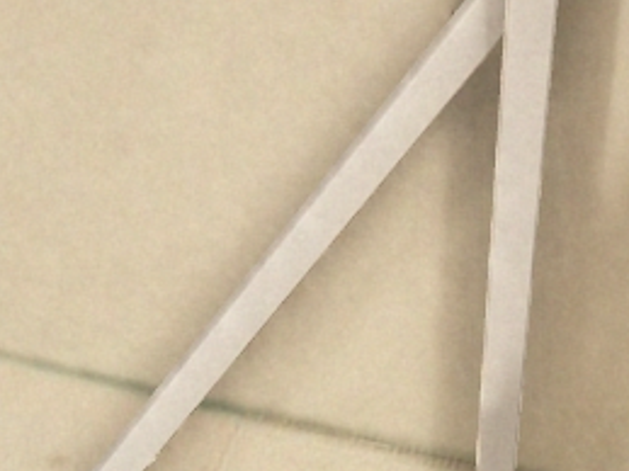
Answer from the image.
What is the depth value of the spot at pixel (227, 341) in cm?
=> roughly 14.7 cm
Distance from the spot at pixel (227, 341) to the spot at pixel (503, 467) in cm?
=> roughly 4.2 cm
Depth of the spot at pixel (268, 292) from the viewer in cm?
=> roughly 14.3 cm
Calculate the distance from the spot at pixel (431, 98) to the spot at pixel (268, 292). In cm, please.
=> roughly 3.4 cm
